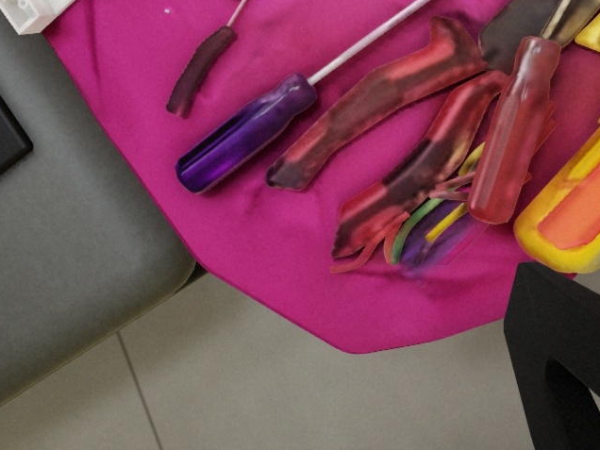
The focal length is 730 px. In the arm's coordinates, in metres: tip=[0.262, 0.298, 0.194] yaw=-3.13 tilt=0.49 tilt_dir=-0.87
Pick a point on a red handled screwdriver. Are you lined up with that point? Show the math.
Red handled screwdriver: pixel (529, 109)
Spot straight below the gripper: (384, 120)
Error right in the image ≈ 0.059 m
Error up in the image ≈ 0.009 m
Image right, in the arm's axes = (cos(yaw), sin(yaw)) = (cos(-3.13), sin(-3.13)) = (-1.000, -0.012)
Image up, in the arm's axes = (-sin(yaw), cos(yaw)) = (0.012, -1.000)
Move = error right × image right + error up × image up = 0.059 × (-1.000, -0.012) + 0.009 × (0.012, -1.000) = (-0.059, -0.010) m
New position = tip + move = (0.262, 0.298) + (-0.059, -0.010) = (0.203, 0.288) m
Length of the move = √((-0.059)² + (-0.010)²) = 0.060 m
Lined up (within 0.02 m)? 0.060 ≥ 0.02, so no
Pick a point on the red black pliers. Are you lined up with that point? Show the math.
Red black pliers: pixel (357, 223)
Spot straight below the gripper: (384, 120)
Error right in the image ≈ -0.010 m
Error up in the image ≈ -0.046 m
Image right, in the arm's axes = (cos(yaw), sin(yaw)) = (cos(-3.13), sin(-3.13)) = (-1.000, -0.012)
Image up, in the arm's axes = (-sin(yaw), cos(yaw)) = (0.012, -1.000)
Move = error right × image right + error up × image up = -0.010 × (-1.000, -0.012) + (-0.046) × (0.012, -1.000) = (0.009, 0.046) m
New position = tip + move = (0.262, 0.298) + (0.009, 0.046) = (0.271, 0.344) m
Length of the move = √(0.009² + 0.046²) = 0.047 m
Lined up (within 0.02 m)? 0.047 ≥ 0.02, so no
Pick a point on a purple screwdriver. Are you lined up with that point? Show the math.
Purple screwdriver: pixel (280, 107)
Spot straight below the gripper: (384, 120)
Error right in the image ≈ -0.044 m
Error up in the image ≈ 0.006 m
Image right, in the arm's axes = (cos(yaw), sin(yaw)) = (cos(-3.13), sin(-3.13)) = (-1.000, -0.012)
Image up, in the arm's axes = (-sin(yaw), cos(yaw)) = (0.012, -1.000)
Move = error right × image right + error up × image up = -0.044 × (-1.000, -0.012) + 0.006 × (0.012, -1.000) = (0.044, -0.005) m
New position = tip + move = (0.262, 0.298) + (0.044, -0.005) = (0.306, 0.293) m
Length of the move = √(0.044² + (-0.005)²) = 0.044 m
Lined up (within 0.02 m)? 0.044 ≥ 0.02, so no
